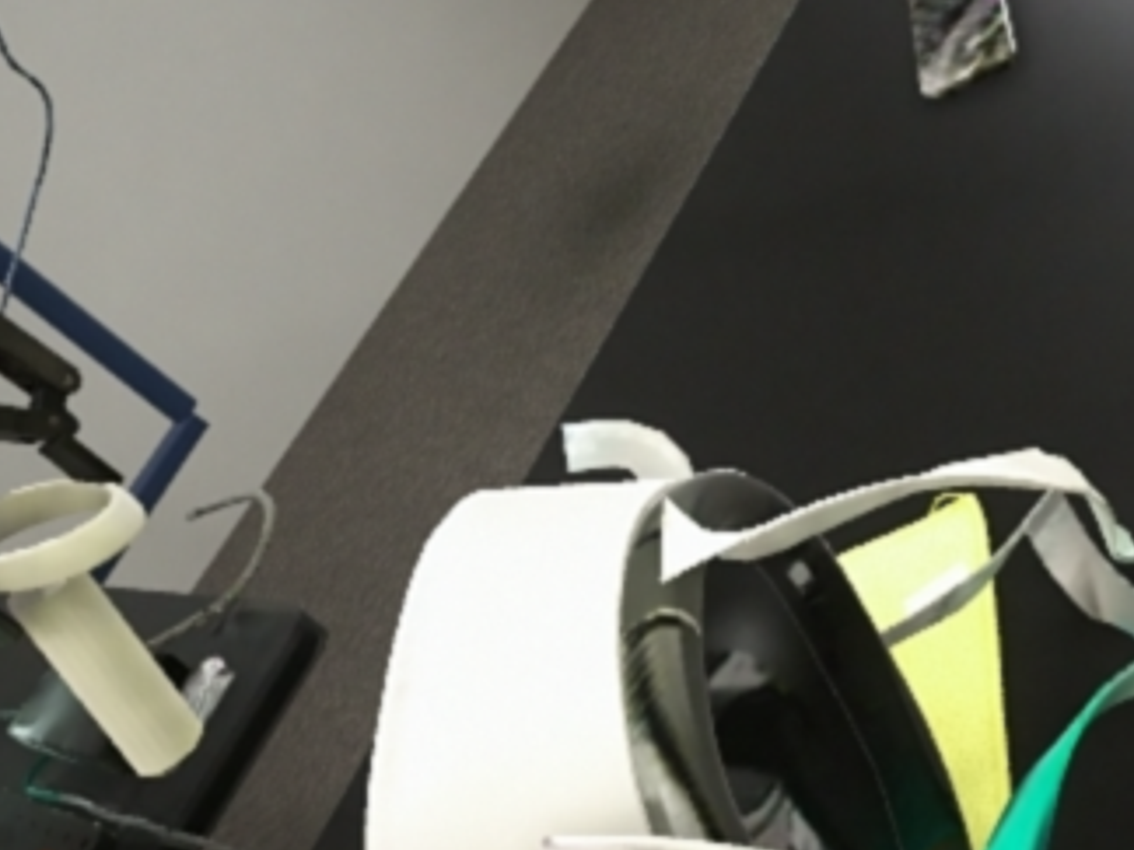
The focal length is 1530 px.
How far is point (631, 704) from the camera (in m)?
0.421
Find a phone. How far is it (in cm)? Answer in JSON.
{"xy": [946, 19], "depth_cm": 95.4}
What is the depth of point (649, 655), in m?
0.425
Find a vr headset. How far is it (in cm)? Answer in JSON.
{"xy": [733, 750], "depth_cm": 54.3}
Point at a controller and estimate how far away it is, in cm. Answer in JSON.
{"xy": [96, 659], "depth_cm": 70.2}
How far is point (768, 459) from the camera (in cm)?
77.5
